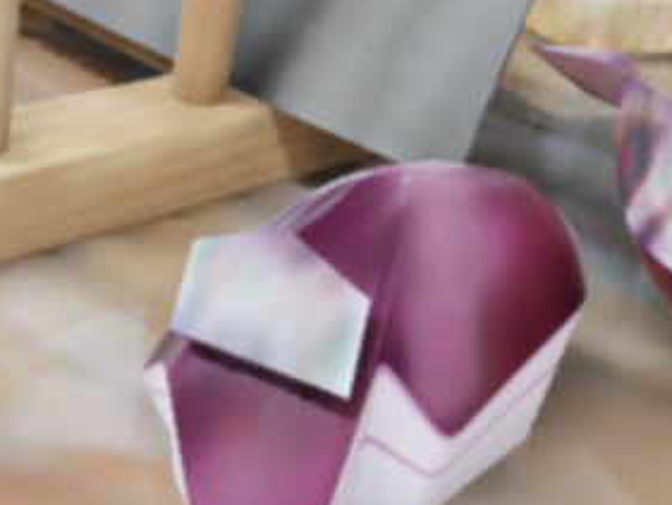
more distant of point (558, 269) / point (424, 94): point (424, 94)
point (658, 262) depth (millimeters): 230
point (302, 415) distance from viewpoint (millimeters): 180
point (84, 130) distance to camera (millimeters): 246
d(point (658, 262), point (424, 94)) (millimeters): 45
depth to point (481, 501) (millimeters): 201
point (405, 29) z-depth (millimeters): 250
